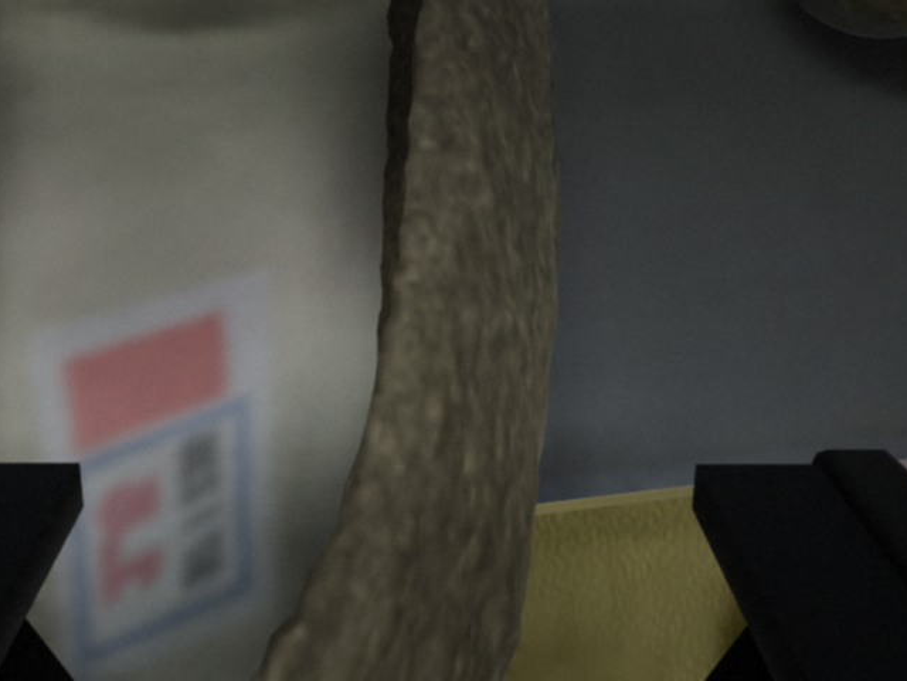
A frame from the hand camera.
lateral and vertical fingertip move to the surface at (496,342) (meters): right 0.010; up 0.004
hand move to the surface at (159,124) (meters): left 0.031; up 0.016; forward 0.094
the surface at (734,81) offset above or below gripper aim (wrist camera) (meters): up 0.016
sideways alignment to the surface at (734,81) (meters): right 0.053
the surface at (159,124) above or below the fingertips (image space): above
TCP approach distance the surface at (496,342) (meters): 0.041
